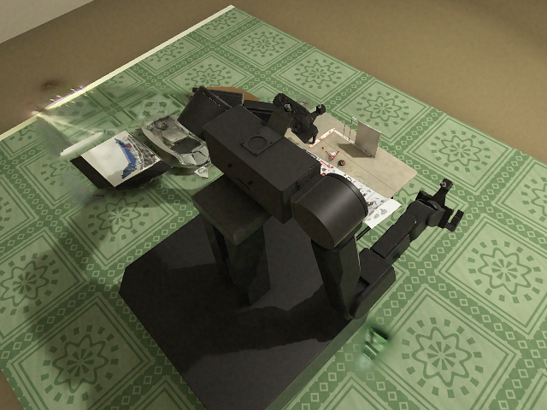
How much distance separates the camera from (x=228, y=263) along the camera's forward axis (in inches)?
45.66

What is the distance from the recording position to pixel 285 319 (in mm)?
1179

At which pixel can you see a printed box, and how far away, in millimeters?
(113, 156), 1830 millimeters

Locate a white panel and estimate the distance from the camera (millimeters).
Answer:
[371, 137], 1487 millimeters

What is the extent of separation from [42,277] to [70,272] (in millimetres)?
106

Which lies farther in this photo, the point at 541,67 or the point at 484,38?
the point at 484,38

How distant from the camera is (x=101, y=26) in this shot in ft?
8.535

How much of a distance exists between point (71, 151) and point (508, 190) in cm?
195.5

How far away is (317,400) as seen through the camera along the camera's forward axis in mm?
1274

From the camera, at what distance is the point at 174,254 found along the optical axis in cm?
132.2

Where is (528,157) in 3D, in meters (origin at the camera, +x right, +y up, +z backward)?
(1.114, 0.207, -1.803)

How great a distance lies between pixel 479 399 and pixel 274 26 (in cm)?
217.8

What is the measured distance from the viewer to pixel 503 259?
152.3 centimetres

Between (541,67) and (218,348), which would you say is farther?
(541,67)

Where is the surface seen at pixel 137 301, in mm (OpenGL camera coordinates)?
(-407, -290, -1234)

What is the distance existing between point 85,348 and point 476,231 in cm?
148.9

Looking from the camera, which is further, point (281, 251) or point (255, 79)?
point (255, 79)

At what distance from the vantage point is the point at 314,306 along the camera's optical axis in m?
1.199

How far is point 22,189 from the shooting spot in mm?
1837
